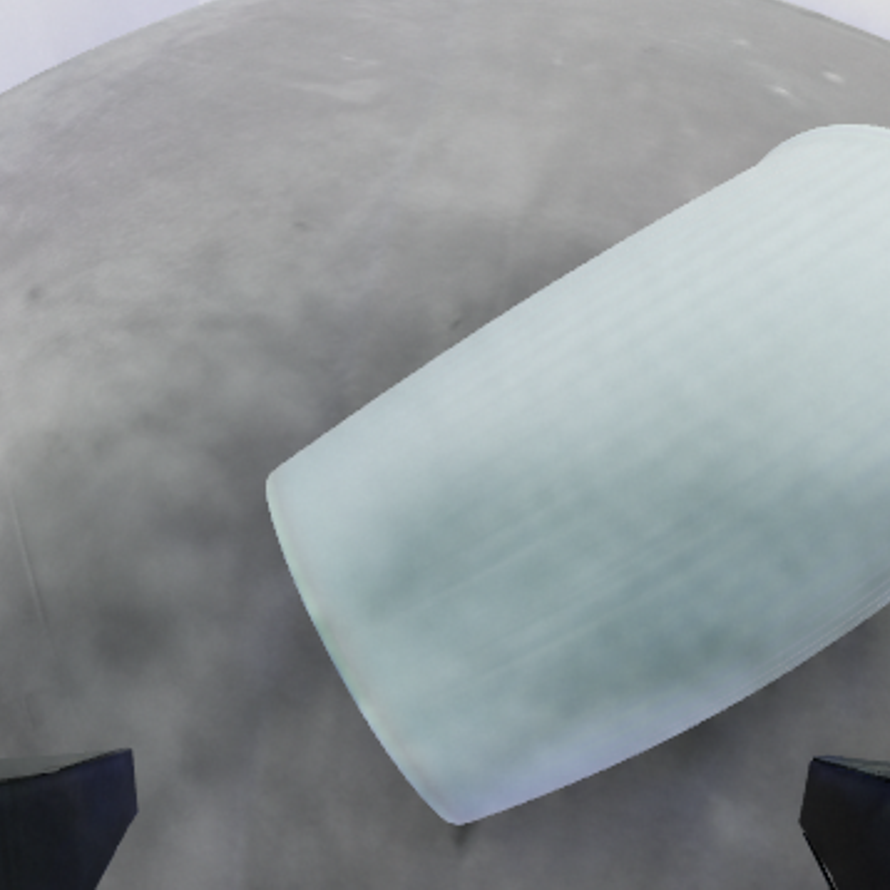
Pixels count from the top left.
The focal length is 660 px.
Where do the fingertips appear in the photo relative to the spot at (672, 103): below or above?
The fingertips appear below the spot at (672, 103) in the photo.
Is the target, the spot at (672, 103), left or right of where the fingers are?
It's right for the spot at (672, 103).
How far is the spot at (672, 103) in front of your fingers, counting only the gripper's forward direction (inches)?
Still 6.8 in.
